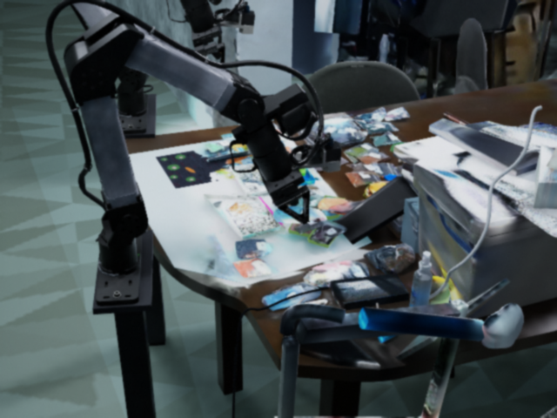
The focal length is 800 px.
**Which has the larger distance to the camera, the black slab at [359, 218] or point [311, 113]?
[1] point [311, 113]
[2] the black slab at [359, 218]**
2

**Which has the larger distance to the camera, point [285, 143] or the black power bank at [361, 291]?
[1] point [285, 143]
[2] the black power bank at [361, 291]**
1

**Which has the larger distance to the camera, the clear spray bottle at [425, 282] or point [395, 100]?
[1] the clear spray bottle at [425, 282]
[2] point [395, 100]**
2

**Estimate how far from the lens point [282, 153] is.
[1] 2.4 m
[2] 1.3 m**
2

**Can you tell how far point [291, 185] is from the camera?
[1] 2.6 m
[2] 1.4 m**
2

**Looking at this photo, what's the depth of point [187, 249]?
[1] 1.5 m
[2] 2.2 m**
1

